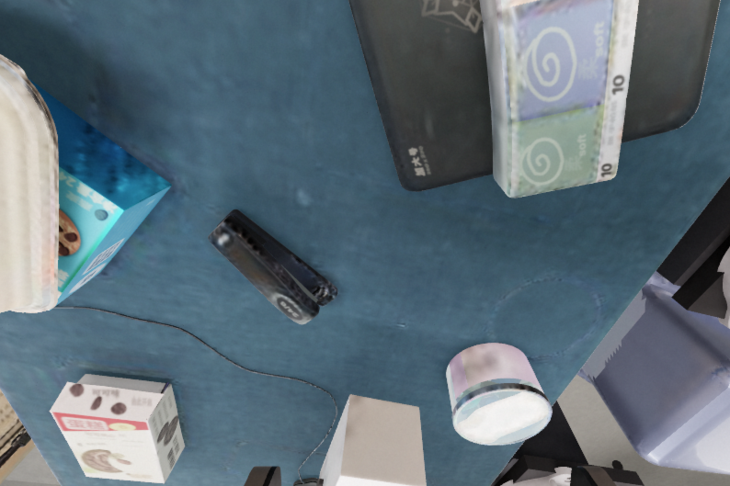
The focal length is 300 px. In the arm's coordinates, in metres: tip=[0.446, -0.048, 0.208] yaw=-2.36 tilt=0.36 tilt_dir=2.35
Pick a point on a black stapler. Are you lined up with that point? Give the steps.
Black stapler: pixel (239, 242)
Going straight down, the gripper lands at: (400, 208)
Error right in the picture ≈ -0.131 m
Error up in the picture ≈ -0.015 m
Picture right, in the arm's axes = (cos(yaw), sin(yaw)) = (cos(-2.36), sin(-2.36)) = (-0.710, -0.704)
Picture up, in the arm's axes = (-sin(yaw), cos(yaw)) = (0.704, -0.710)
Move = error right × picture right + error up × picture up = -0.131 × (-0.710, -0.704) + (-0.015) × (0.704, -0.710) = (0.082, 0.103) m
New position = tip + move = (0.446, -0.048) + (0.082, 0.103) = (0.528, 0.055) m
Length of the move = √(0.082² + 0.103²) = 0.132 m
Lined up (within 0.02 m)? 0.132 ≥ 0.02, so no
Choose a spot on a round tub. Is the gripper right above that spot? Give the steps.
Round tub: pixel (467, 367)
Going straight down, the gripper lands at: (400, 208)
Error right in the picture ≈ 0.075 m
Error up in the picture ≈ -0.183 m
Picture right, in the arm's axes = (cos(yaw), sin(yaw)) = (cos(-2.36), sin(-2.36)) = (-0.710, -0.704)
Picture up, in the arm's axes = (-sin(yaw), cos(yaw)) = (0.704, -0.710)
Move = error right × picture right + error up × picture up = 0.075 × (-0.710, -0.704) + (-0.183) × (0.704, -0.710) = (-0.182, 0.077) m
New position = tip + move = (0.446, -0.048) + (-0.182, 0.077) = (0.264, 0.029) m
Length of the move = √((-0.182)² + 0.077²) = 0.198 m
Lined up (within 0.02 m)? 0.198 ≥ 0.02, so no
